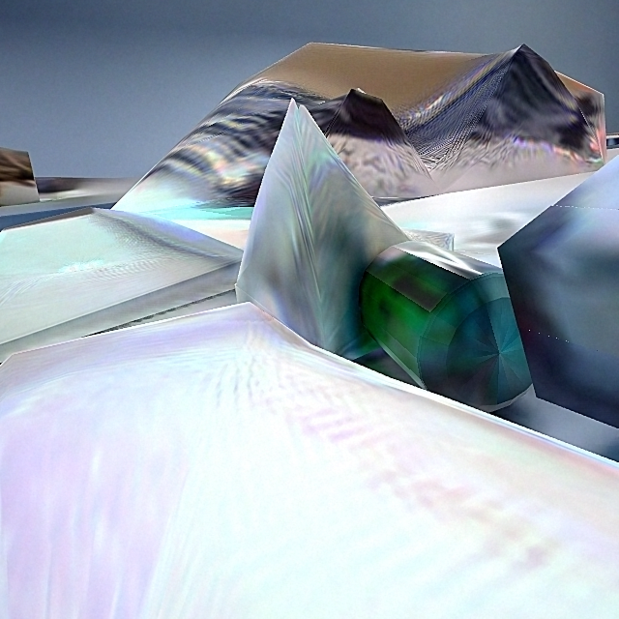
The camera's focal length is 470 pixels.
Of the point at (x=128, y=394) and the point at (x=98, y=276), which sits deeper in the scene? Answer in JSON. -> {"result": "point at (x=98, y=276)"}
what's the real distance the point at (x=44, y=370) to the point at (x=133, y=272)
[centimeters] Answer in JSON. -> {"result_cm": 18.5}
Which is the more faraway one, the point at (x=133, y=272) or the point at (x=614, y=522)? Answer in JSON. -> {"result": "point at (x=133, y=272)"}
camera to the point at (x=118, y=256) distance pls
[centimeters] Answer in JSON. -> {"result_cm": 36.5}
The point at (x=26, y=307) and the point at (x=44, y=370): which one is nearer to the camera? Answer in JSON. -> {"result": "point at (x=44, y=370)"}
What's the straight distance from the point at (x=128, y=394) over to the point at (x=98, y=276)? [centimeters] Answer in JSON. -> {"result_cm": 23.9}
